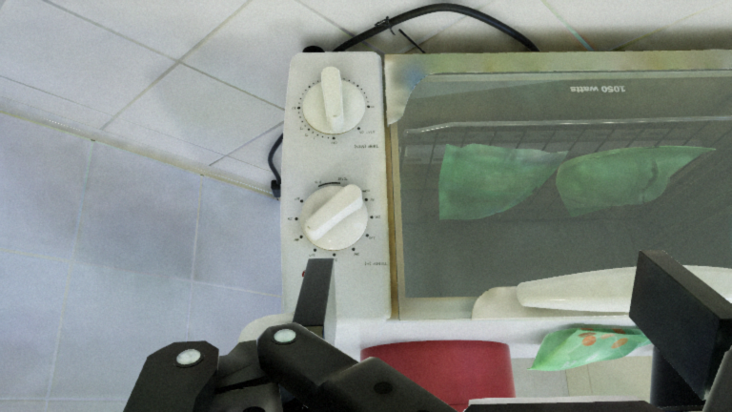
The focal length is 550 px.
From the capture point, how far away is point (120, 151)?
520mm

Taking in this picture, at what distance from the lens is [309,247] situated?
1.049ft

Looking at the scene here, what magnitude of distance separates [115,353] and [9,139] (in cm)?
19.8

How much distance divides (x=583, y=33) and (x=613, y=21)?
20 millimetres

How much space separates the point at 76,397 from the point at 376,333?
0.870 ft

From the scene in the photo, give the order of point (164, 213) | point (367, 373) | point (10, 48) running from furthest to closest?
1. point (164, 213)
2. point (10, 48)
3. point (367, 373)

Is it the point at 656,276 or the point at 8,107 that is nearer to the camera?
the point at 656,276

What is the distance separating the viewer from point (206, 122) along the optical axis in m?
0.494

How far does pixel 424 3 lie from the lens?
1.174 ft

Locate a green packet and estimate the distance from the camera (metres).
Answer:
[555, 352], 0.343 metres

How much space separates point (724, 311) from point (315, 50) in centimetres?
32.4

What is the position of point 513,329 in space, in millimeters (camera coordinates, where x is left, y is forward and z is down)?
(-92, 342, 77)

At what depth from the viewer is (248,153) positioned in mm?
552

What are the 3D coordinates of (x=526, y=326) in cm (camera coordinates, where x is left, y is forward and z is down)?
(-9.7, 33.2, 7.3)

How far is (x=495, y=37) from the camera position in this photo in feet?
1.286

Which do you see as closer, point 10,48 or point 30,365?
point 10,48

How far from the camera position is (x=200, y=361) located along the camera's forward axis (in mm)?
104

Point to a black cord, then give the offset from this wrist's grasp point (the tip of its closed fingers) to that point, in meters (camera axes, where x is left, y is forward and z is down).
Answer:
(508,30), offset (-0.064, 0.207, -0.138)

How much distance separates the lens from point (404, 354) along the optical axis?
1.254 feet
